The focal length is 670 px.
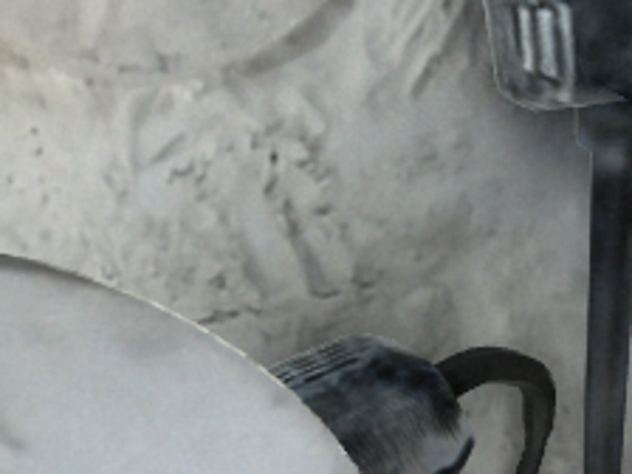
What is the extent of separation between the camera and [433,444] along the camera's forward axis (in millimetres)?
208

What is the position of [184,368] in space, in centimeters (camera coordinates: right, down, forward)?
(-2.3, 2.3, 11.2)

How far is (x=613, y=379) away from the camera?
23.5 cm

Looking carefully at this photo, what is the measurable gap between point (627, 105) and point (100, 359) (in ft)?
0.60

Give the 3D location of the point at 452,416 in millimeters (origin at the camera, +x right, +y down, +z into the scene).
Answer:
(37, 55, 210)

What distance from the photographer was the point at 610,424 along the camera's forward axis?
23.5cm

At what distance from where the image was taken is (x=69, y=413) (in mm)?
107

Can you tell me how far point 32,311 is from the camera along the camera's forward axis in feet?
0.34

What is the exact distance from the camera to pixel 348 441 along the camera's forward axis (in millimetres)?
199

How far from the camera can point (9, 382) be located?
0.341 ft

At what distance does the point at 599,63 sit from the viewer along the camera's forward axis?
0.701ft

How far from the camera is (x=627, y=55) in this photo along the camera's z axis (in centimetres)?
21.3

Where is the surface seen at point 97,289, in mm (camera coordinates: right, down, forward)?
(-37, 9, 108)

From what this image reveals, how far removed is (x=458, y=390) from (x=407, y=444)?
32mm
